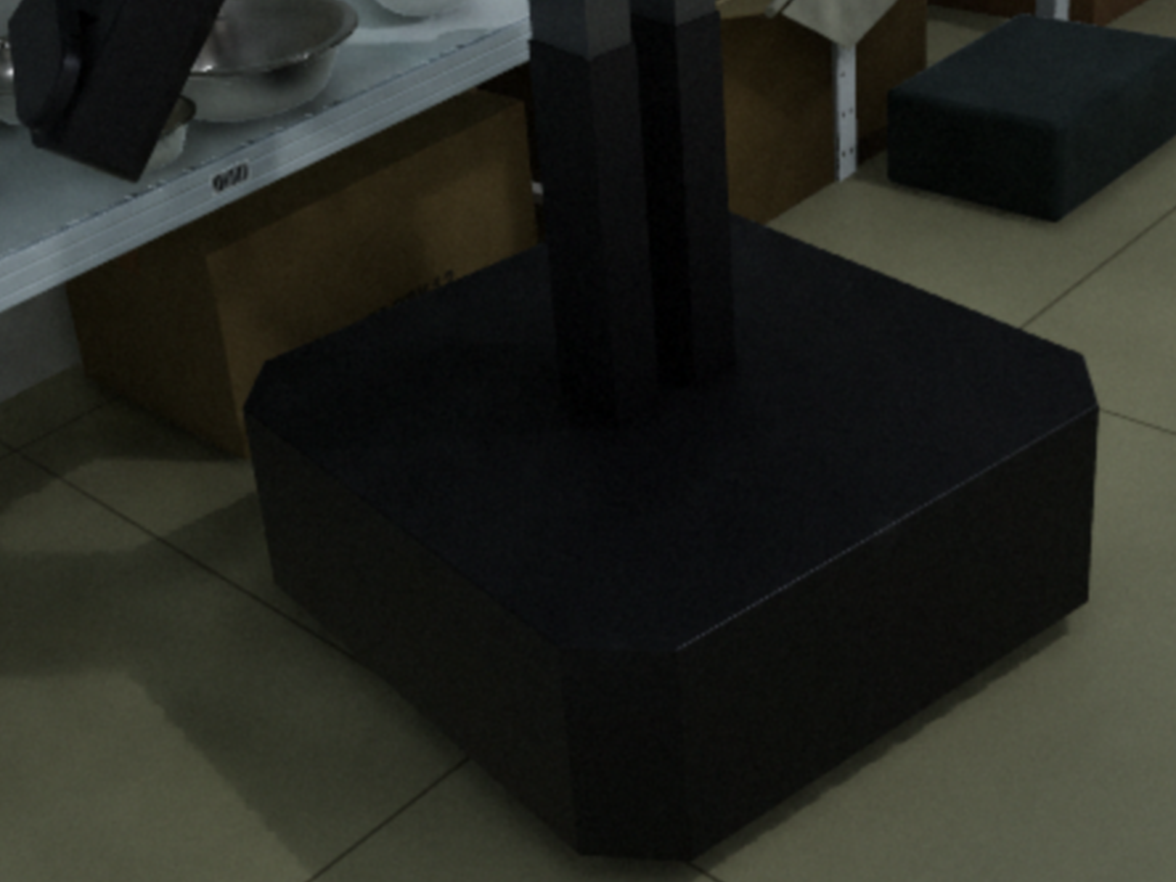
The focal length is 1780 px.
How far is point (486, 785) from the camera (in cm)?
154.8
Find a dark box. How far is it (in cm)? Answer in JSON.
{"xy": [1036, 157], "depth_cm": 230.9}
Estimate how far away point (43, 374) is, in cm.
231.4
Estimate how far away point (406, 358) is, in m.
1.751
